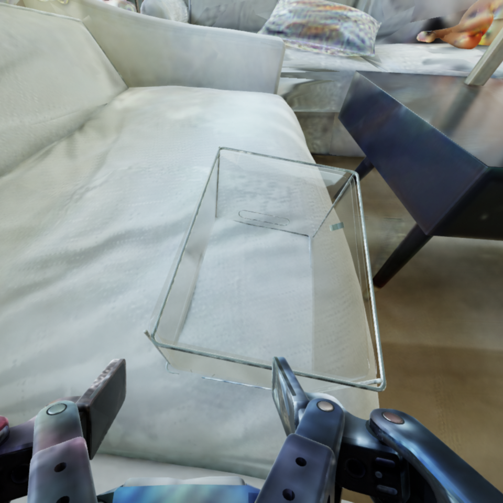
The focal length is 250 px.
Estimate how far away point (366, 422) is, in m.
0.082
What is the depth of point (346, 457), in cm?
7.6
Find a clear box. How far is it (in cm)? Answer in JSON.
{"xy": [214, 315], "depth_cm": 15.1}
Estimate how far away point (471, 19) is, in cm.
109.1
